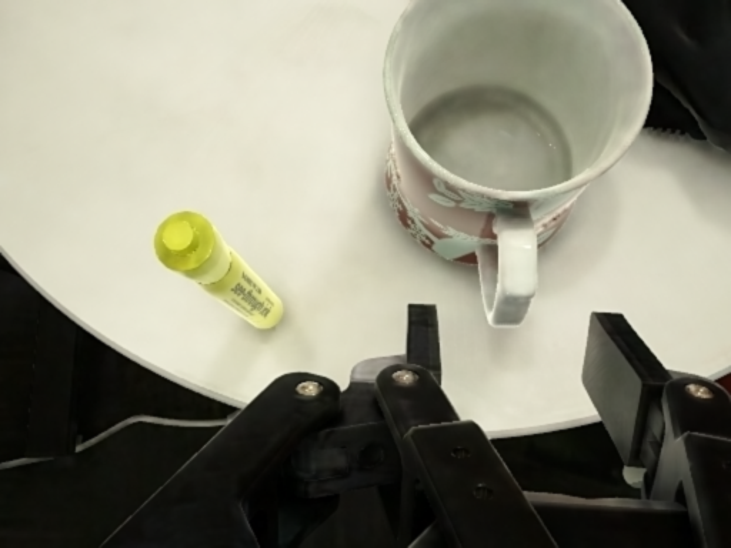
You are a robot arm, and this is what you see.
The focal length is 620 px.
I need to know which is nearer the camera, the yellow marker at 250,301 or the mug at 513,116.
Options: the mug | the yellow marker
the yellow marker
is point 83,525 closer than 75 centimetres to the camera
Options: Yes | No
No
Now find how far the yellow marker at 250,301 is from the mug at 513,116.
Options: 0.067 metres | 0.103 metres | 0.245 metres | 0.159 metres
0.159 metres
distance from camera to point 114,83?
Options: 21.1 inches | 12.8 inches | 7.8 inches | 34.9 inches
12.8 inches
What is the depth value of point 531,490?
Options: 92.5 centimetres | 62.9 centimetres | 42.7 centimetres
92.5 centimetres
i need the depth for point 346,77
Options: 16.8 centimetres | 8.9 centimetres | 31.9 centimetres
31.9 centimetres
